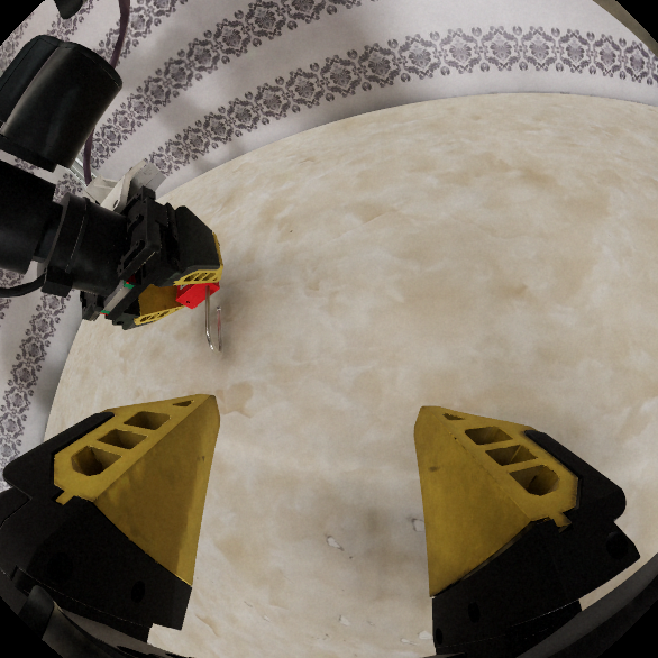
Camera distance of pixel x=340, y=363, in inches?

7.7 inches

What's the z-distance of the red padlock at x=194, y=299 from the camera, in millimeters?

242 millimeters

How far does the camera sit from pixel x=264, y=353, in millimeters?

225 millimeters

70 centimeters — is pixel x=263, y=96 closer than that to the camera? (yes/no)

yes

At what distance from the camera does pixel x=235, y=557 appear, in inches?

6.1 inches

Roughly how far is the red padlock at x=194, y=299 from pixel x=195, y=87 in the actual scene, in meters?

0.403 meters

